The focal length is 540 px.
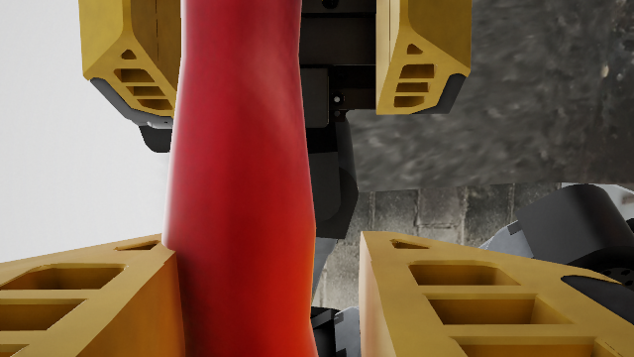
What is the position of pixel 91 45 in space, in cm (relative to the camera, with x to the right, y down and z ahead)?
(-6.5, -3.9, 15.6)

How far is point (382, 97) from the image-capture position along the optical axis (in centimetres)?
18.2

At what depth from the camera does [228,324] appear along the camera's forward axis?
0.070m

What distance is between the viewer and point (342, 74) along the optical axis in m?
0.241

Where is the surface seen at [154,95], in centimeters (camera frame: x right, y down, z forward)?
(-5.4, -2.8, 17.9)

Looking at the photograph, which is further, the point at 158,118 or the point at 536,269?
the point at 158,118

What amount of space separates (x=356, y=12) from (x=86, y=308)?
0.184 m

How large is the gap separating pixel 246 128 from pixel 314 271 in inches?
13.18

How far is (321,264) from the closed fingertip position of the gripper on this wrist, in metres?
0.302

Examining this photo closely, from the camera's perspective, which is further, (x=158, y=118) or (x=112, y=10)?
(x=158, y=118)

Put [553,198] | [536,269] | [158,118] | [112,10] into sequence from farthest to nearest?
[553,198]
[158,118]
[112,10]
[536,269]

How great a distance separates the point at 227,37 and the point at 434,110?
0.140 meters

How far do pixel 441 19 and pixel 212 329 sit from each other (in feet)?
0.364

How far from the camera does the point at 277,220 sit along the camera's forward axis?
6.9cm

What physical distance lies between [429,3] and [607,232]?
1.015ft

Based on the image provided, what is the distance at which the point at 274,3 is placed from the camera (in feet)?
0.210

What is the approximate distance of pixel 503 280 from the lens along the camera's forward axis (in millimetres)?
61

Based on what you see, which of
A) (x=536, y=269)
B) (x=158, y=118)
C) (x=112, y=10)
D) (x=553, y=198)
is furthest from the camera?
(x=553, y=198)

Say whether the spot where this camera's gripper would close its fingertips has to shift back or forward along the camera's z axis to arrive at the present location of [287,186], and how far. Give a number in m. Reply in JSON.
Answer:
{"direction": "back", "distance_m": 0.019}

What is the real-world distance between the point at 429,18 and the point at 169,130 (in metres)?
0.211

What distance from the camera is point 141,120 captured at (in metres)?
0.203

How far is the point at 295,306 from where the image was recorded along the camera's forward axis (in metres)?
0.074

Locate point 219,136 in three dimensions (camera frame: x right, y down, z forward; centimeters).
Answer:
(-1.2, -0.5, 6.5)

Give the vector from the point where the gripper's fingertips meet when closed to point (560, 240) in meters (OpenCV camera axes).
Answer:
(0.186, 0.033, 0.310)

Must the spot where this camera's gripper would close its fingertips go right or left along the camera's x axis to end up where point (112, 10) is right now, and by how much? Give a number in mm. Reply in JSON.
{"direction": "left", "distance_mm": 48}

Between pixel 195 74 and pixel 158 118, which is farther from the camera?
pixel 158 118

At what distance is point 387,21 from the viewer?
0.526ft
